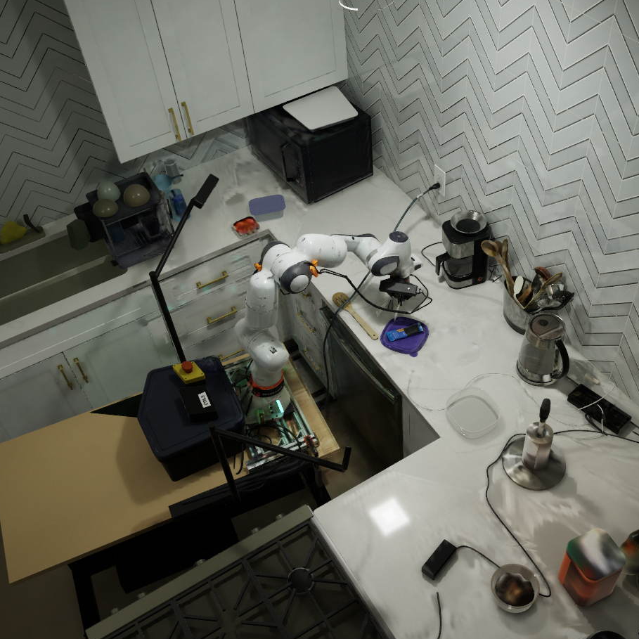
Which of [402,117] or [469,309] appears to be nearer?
[469,309]

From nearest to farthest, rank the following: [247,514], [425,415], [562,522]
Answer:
[562,522] < [425,415] < [247,514]

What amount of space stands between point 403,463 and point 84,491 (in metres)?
1.176

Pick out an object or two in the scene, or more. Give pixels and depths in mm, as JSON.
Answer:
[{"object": "orange canister", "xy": [582, 578], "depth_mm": 2066}, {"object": "paper towel holder", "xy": [555, 468], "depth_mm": 2462}, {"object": "small round bowl", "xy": [516, 597], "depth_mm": 2166}]

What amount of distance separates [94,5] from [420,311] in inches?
65.31

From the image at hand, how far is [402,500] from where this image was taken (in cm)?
245.3

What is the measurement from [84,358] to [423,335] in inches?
60.35

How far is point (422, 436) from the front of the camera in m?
2.815

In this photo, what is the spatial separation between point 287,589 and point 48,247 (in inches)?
82.51

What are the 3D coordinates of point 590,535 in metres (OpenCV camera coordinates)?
(0.756, 0.601, 2.112)

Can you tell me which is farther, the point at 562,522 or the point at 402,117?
the point at 402,117

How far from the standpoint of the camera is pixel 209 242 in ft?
11.188

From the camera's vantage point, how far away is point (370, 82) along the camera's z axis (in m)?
3.351

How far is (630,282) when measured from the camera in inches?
93.33

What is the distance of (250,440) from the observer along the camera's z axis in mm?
2295

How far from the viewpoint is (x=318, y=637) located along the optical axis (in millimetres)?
2186

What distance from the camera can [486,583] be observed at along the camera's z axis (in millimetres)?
2244

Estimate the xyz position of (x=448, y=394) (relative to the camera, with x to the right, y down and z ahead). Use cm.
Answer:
(46.3, 26.9, 272.0)
